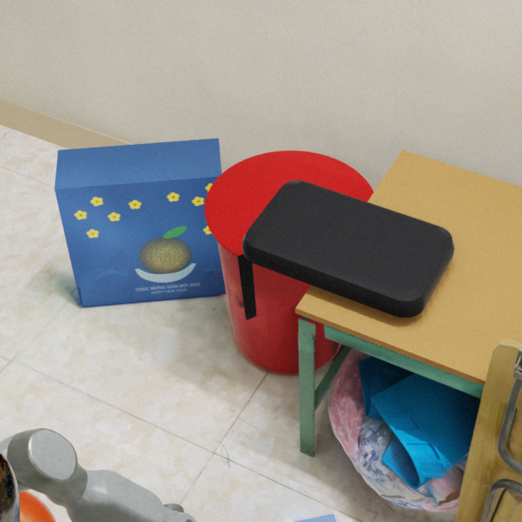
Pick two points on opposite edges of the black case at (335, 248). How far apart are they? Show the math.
Actual size ≈ 42.2 cm
Edges: (242, 250), (454, 247)
Size in pixels = √((454 − 242)² + (250 − 247)²) = 212 px
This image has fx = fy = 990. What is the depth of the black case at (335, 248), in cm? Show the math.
Distance from the camera = focal length × actual size ÷ size in pixels = 990 × 42.2 ÷ 212 = 197.1 cm
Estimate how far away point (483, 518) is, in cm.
197.4
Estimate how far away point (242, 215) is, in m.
2.217
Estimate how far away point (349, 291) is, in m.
1.906
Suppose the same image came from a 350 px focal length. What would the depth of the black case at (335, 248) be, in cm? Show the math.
Distance from the camera = focal length × actual size ÷ size in pixels = 350 × 42.2 ÷ 212 = 69.7 cm
